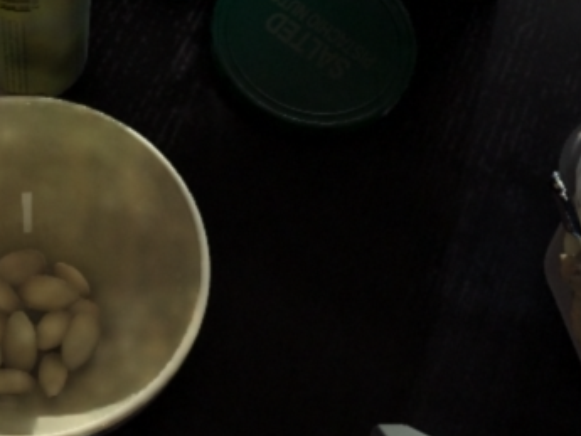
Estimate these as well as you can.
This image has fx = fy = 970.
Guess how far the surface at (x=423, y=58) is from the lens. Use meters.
0.433

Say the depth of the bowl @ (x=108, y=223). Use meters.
0.338

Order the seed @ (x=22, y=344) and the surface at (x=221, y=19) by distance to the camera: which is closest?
seed @ (x=22, y=344)

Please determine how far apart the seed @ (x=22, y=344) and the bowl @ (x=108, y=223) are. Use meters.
0.052

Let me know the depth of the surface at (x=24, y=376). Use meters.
0.322

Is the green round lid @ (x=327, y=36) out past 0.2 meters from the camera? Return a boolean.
true

